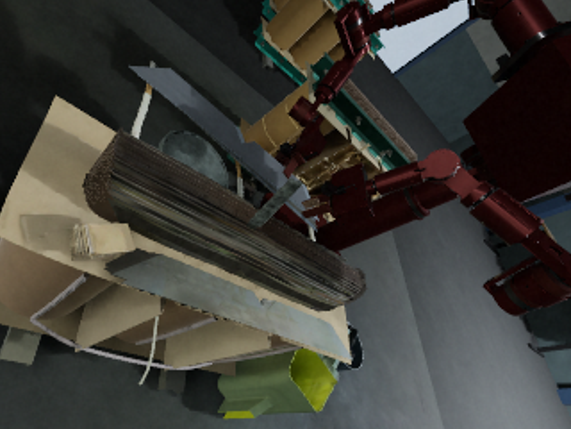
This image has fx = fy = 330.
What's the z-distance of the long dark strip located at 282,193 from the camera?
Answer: 509 mm
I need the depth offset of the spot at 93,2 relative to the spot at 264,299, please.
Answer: 825 mm
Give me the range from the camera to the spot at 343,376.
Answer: 1781 mm
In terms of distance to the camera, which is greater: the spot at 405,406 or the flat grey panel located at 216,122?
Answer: The spot at 405,406
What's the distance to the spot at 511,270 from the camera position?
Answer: 770 mm
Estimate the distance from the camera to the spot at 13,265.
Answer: 509 mm
